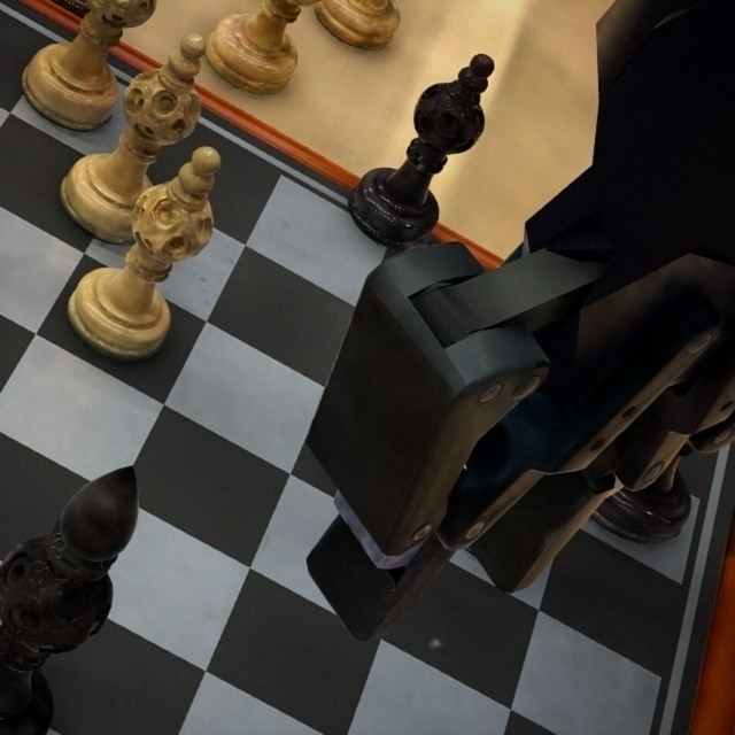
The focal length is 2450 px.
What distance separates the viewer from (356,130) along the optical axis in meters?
0.825

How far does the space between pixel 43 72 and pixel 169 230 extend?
0.104m

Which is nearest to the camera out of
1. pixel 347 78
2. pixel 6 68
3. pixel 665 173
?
pixel 665 173

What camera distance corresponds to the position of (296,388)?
0.693 metres

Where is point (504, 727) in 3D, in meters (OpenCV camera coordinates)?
(0.036, 0.094, 0.640)

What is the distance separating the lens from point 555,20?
93.1 centimetres

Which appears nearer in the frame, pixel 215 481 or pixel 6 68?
pixel 215 481

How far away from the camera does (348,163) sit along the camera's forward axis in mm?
810

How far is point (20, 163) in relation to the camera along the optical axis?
0.704m

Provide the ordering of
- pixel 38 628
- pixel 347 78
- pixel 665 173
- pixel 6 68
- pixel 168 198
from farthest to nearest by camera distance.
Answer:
pixel 347 78, pixel 6 68, pixel 168 198, pixel 38 628, pixel 665 173

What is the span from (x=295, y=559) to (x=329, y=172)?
0.165m

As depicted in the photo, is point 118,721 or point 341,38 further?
point 341,38

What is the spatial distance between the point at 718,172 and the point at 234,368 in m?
0.319

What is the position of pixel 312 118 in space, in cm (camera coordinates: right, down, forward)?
(-1.8, -8.3, 81.8)

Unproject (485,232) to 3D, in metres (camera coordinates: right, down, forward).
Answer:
(0.039, -0.045, 0.819)

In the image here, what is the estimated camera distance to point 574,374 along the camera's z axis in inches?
16.54

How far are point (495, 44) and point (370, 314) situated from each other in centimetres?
51.7

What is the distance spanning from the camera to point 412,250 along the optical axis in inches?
15.56

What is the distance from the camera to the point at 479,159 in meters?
0.846

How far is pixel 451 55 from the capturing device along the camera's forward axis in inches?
34.72

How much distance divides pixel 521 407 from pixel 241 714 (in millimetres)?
196

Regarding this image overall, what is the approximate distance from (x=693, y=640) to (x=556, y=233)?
0.318 metres

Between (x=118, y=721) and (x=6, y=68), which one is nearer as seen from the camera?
(x=118, y=721)
